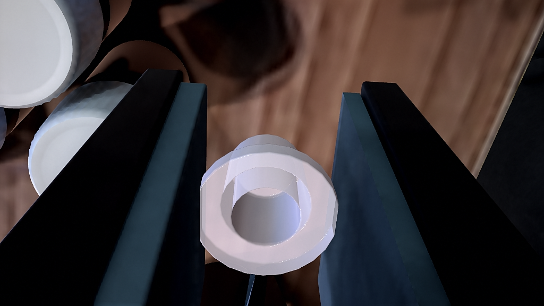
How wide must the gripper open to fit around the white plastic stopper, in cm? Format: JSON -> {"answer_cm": 1.6}
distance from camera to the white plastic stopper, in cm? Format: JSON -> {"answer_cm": 7.1}
